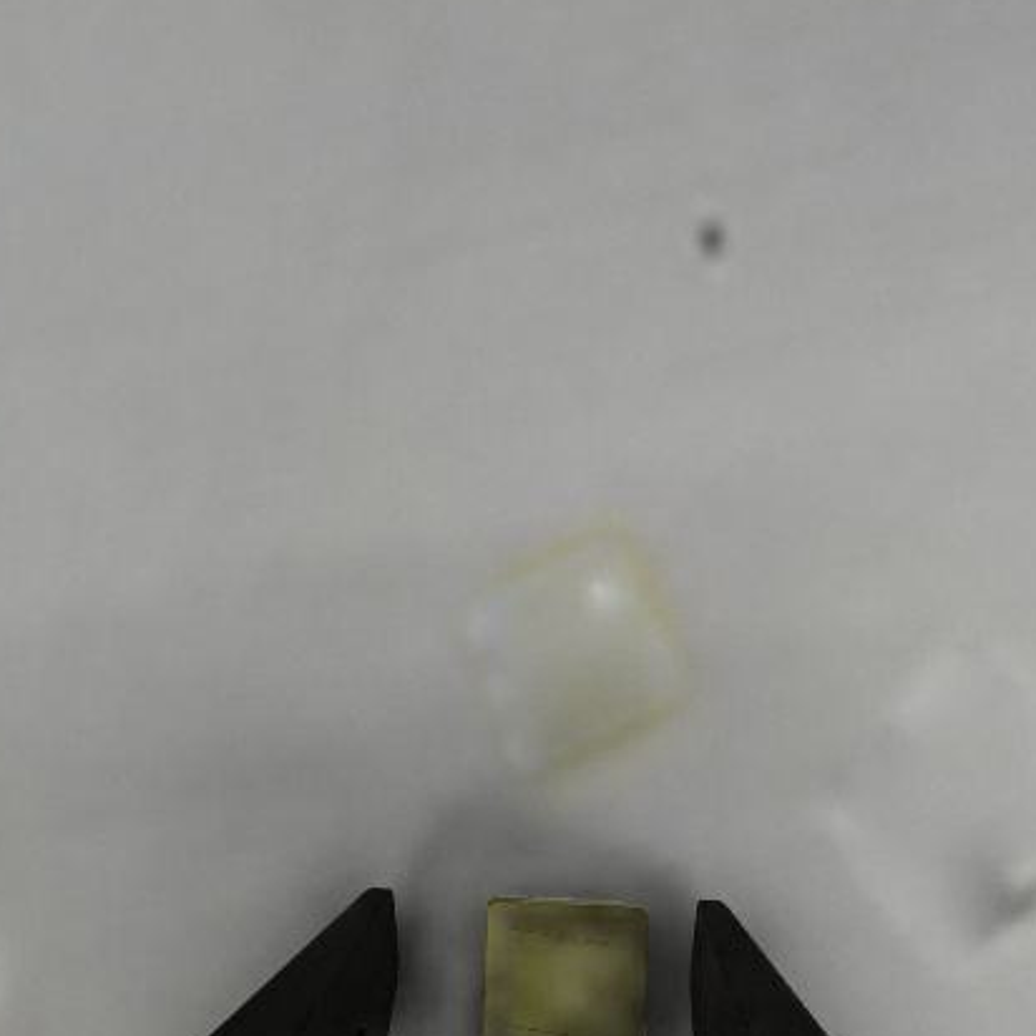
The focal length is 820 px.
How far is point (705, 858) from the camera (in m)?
0.105
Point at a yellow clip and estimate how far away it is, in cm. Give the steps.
Pixel: (567, 1024)
Endpoints: (483, 992), (646, 998)
Size in pixels = √((646 − 483)² + (998 − 992)²) = 163 px
True size ≈ 2.0 cm
Depth = focal length × true size ÷ size in pixels = 820 × 2.0 ÷ 163 = 10.1 cm
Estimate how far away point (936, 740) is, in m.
0.106
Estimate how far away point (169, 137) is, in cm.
11.9
